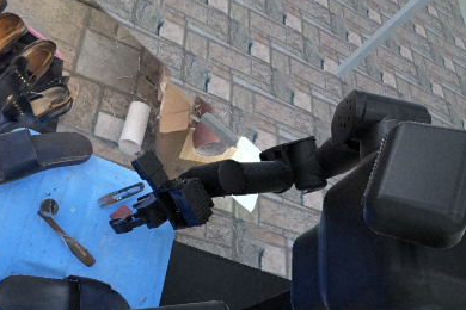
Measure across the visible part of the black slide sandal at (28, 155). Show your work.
Real size ≈ 10.2 cm
Edges: (21, 128), (33, 173)
Size in pixels = sqrt((33 - 21)^2 + (173 - 128)^2) = 47 px
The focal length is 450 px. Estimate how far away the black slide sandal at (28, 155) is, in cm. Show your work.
Depth = focal length * real size / size in pixels = 450 * 10.2 / 47 = 97.7 cm
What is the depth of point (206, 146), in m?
1.57
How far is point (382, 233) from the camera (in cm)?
55.7
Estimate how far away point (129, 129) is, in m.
1.77
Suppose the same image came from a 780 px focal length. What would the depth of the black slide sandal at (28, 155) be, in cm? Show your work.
Depth = focal length * real size / size in pixels = 780 * 10.2 / 47 = 169.3 cm
